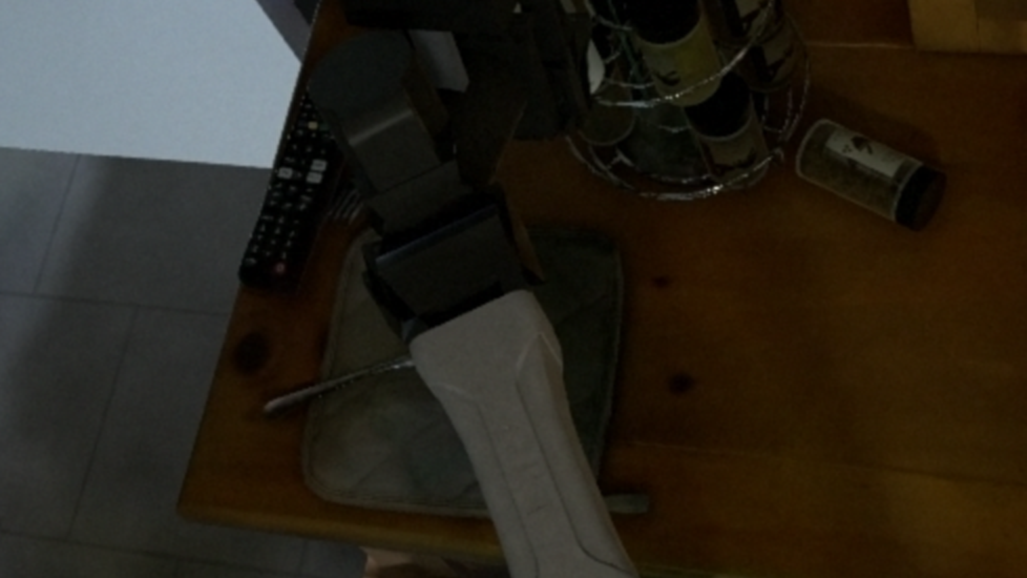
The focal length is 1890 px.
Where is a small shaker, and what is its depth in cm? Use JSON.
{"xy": [872, 173], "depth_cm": 123.9}
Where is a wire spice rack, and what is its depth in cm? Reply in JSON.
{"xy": [668, 158], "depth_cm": 132.7}
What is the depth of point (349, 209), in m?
1.38
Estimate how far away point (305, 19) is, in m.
1.70
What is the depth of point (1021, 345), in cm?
120.0
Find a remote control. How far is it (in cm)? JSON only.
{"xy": [263, 257], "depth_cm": 136.1}
